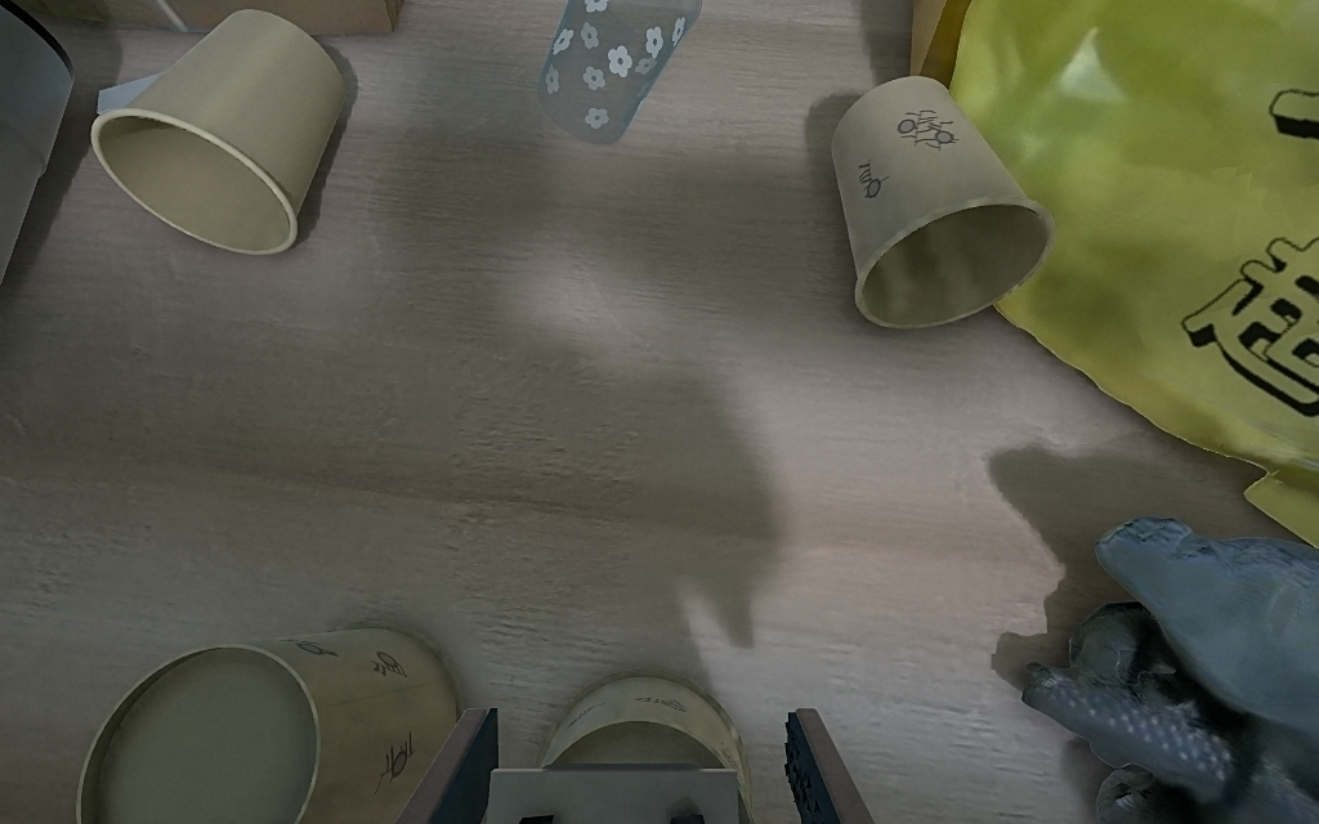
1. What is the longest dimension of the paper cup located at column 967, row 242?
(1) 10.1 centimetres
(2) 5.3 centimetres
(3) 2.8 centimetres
1
